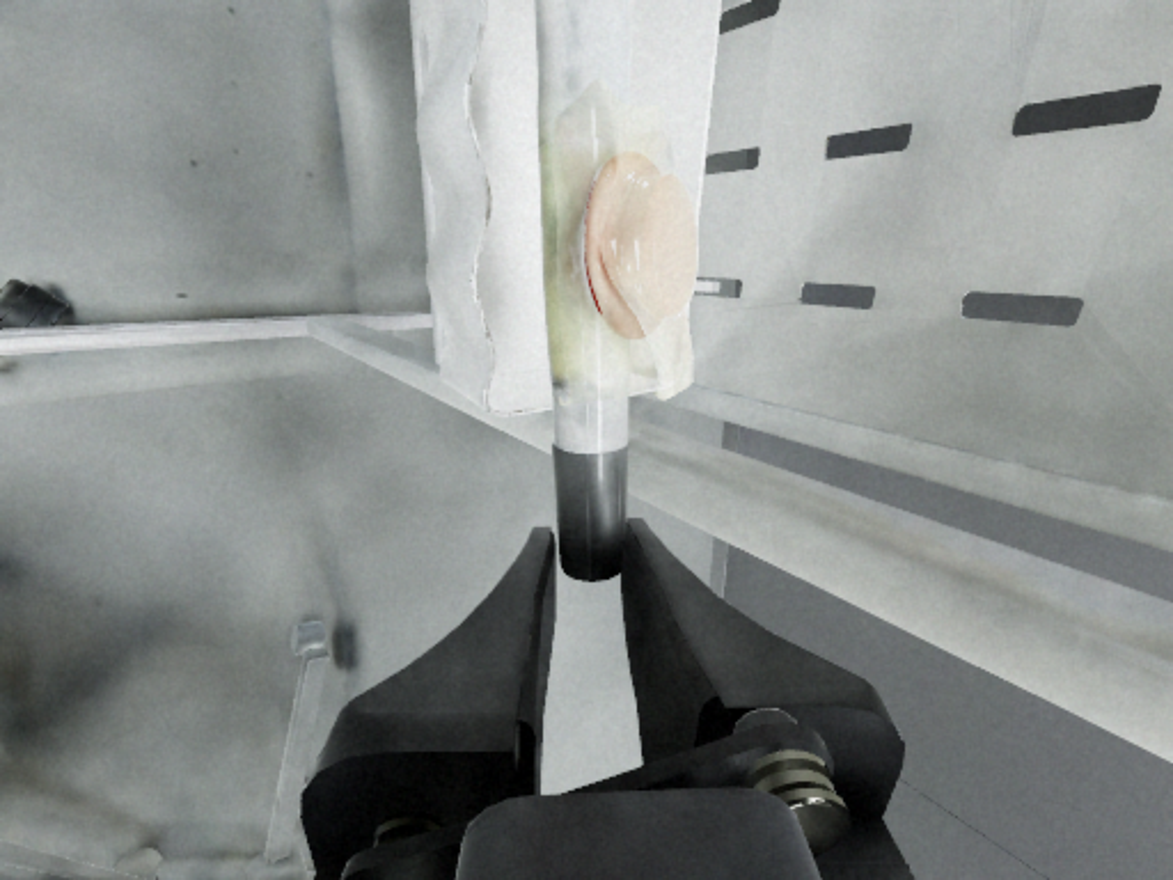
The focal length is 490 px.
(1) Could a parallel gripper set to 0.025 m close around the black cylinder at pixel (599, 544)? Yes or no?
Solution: Yes.
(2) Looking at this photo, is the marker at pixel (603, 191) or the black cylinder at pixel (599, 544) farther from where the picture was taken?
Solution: The black cylinder.
